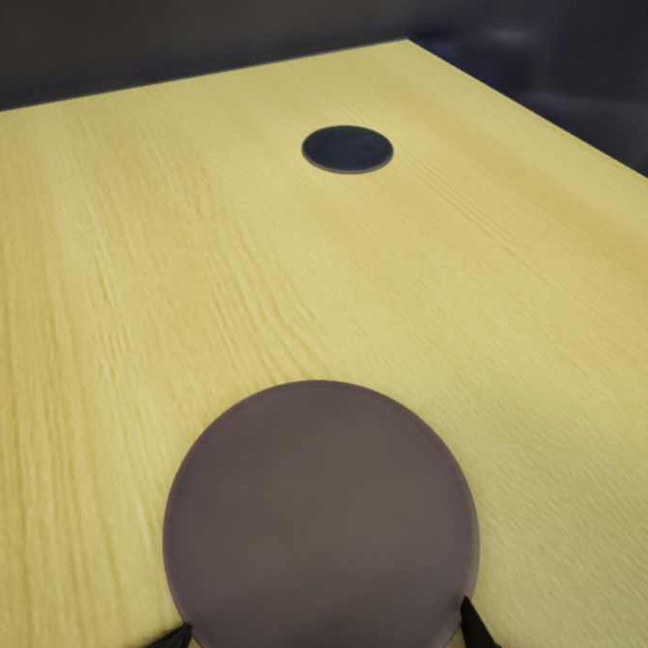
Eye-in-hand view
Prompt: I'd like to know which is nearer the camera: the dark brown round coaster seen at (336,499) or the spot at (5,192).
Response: the dark brown round coaster seen at (336,499)

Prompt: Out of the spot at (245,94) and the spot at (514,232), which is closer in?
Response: the spot at (514,232)

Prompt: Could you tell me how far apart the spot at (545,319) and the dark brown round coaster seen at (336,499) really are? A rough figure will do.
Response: 13 cm

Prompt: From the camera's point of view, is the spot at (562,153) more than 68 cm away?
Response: no

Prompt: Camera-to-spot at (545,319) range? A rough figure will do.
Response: 22 cm

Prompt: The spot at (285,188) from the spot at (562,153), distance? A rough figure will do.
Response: 18 cm

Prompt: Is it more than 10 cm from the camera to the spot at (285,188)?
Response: yes

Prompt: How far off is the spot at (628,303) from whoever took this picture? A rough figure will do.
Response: 23 cm

